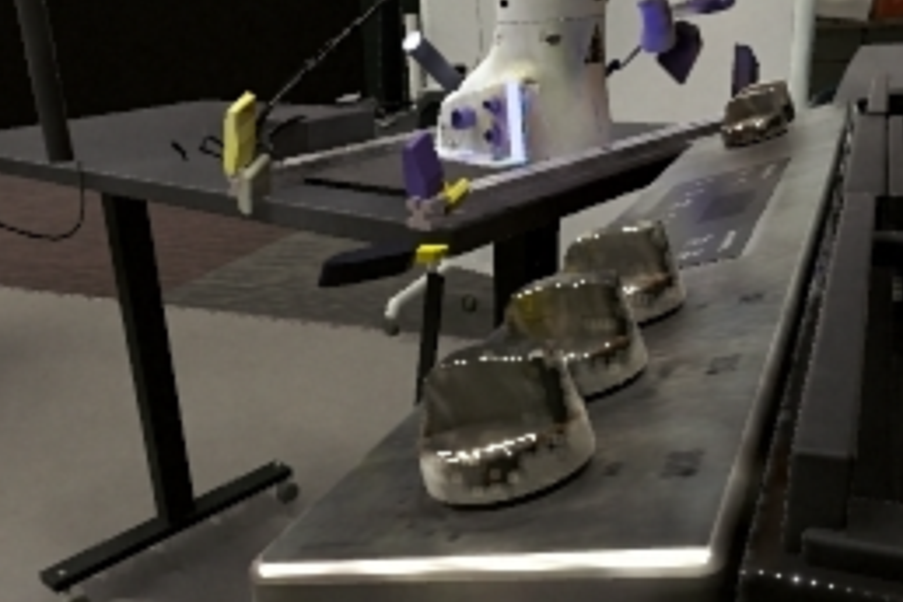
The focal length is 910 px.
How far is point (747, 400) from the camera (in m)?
0.259
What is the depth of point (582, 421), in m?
0.249
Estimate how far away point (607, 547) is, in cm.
20.7
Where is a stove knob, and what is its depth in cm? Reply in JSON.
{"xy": [474, 453], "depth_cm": 24.0}
